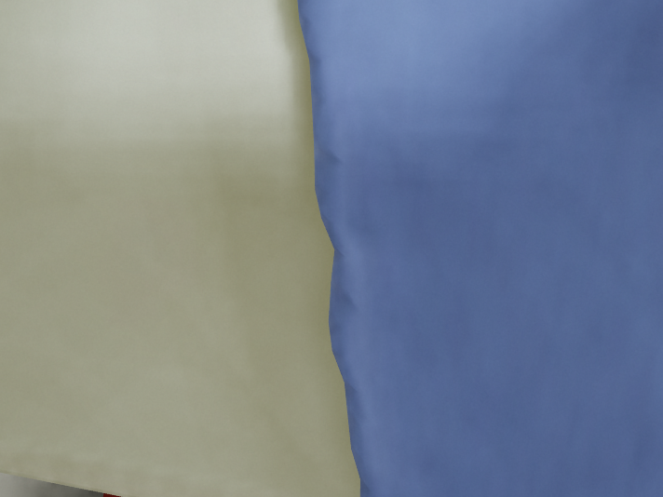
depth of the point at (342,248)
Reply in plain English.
12.3cm, roughly.
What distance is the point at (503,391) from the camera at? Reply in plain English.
It's about 12.6cm away.
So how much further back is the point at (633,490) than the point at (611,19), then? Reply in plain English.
It's 2.4cm farther away.
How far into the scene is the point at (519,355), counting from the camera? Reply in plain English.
It's about 12.4cm away.
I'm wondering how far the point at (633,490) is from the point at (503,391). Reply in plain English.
Approximately 1.8cm.
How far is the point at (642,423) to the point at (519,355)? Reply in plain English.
Roughly 1.4cm in a straight line.
